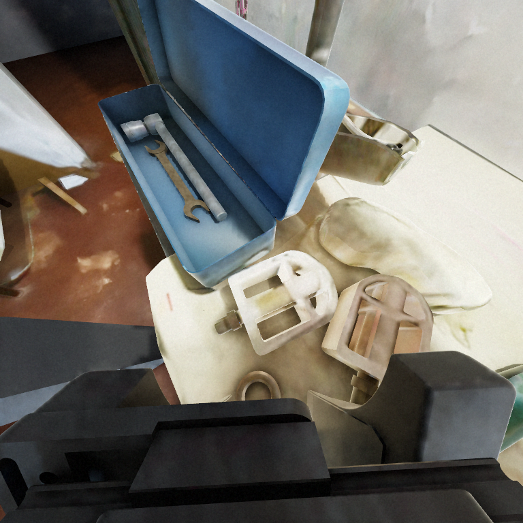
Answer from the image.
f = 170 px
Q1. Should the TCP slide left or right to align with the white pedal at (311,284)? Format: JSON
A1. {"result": "right"}

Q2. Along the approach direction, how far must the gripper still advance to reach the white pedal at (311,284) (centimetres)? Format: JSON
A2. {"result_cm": 2.5}

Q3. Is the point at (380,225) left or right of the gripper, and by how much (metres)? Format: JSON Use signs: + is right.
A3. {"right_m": 0.093}

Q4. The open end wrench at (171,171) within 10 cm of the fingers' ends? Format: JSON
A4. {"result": false}

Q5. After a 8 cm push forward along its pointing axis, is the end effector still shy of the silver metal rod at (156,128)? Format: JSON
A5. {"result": true}

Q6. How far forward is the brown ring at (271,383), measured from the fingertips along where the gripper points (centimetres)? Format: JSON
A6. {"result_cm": 0.8}

